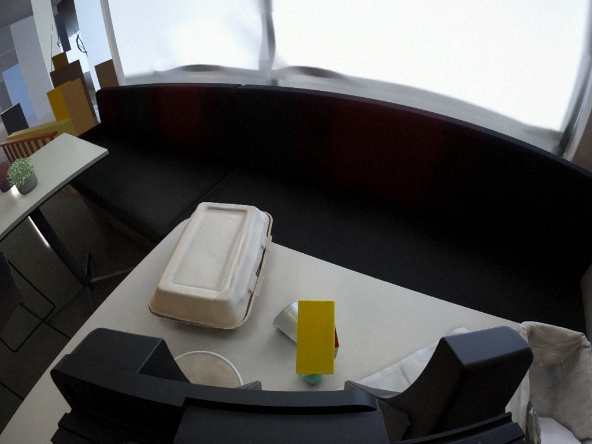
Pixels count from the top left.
In camera coordinates, the point at (310,346) has a depth of 201 mm.
The depth offset of the point at (136,174) relative to the takeout clamshell box at (213,273) is 862 mm.
Of the point at (454,325) and the yellow block at (315,318), the one nearer the lens is the yellow block at (315,318).
The distance of the takeout clamshell box at (213,273) from the point at (50,170) is about 1025 mm.
The point at (292,154) sits 1011 mm from the camera.
The picture puts the point at (224,358) at a depth of 239 mm.
